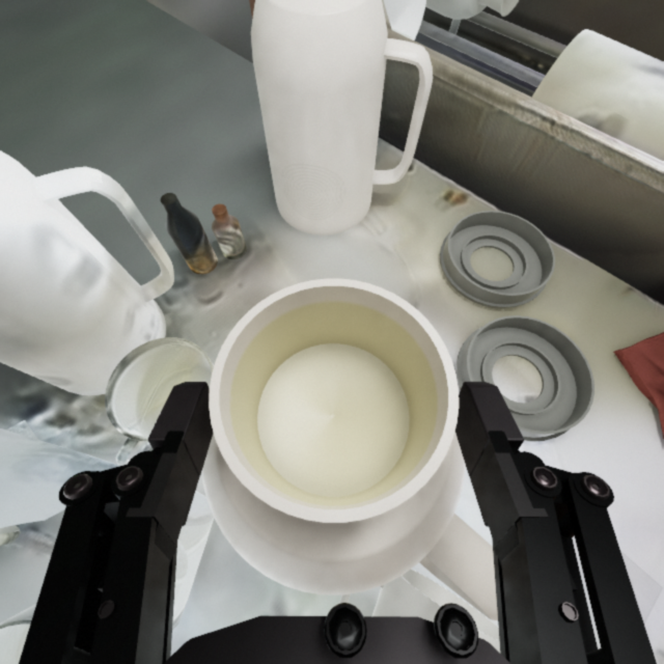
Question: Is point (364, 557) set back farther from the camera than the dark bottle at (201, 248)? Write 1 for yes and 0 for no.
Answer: 0

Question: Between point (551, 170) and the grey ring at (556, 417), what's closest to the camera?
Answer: That's the grey ring at (556, 417).

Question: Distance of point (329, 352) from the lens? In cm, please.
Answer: Roughly 13.1 centimetres.

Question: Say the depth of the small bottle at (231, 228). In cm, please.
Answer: It's 40.5 centimetres away.

